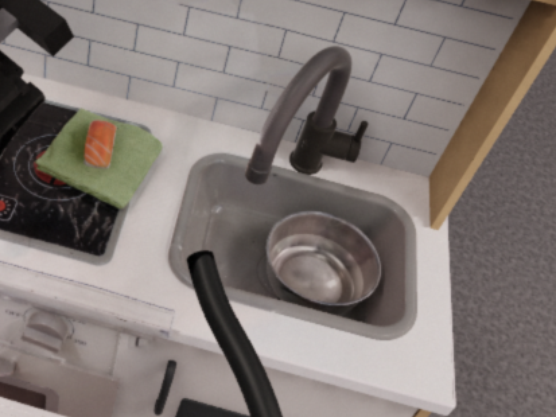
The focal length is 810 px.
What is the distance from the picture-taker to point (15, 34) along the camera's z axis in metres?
0.863

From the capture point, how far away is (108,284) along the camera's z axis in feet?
2.482

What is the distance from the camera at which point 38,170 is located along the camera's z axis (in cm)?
81.4

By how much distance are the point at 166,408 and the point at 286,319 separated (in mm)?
188

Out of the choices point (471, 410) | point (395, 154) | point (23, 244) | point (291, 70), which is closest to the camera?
point (23, 244)

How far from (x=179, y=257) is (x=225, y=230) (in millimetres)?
133

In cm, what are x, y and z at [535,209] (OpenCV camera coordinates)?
(56.3, -0.4, 192.9)

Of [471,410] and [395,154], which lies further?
[471,410]

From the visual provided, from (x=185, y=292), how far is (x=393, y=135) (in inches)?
11.93

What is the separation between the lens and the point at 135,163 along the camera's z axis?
84.1 cm

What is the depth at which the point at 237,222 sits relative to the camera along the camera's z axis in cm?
92.9

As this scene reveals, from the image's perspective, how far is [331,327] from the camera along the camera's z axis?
79.2 centimetres

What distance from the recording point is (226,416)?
86.2 centimetres

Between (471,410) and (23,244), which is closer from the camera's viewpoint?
(23,244)

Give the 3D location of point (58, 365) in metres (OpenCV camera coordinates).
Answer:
(-0.227, 0.163, 0.832)

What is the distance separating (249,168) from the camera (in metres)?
0.775

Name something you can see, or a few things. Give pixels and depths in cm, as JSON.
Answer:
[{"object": "green towel", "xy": [133, 139], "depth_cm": 86.1}]

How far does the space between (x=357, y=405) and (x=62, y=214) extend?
0.338 metres
